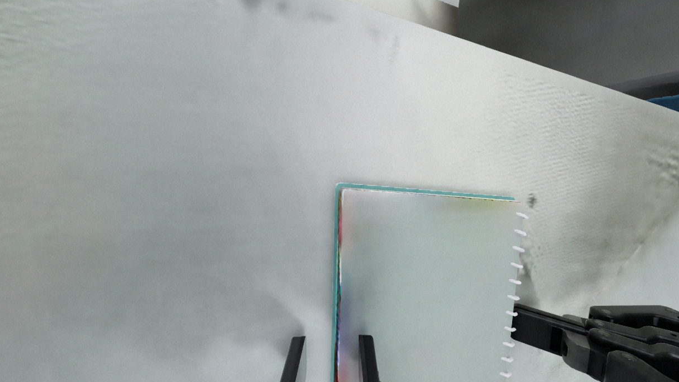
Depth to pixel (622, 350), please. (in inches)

5.3

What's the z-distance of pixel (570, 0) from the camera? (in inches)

38.7

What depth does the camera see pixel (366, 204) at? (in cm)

12.5

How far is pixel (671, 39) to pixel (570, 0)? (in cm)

40.8

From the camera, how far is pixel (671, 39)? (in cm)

72.7

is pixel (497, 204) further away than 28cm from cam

no

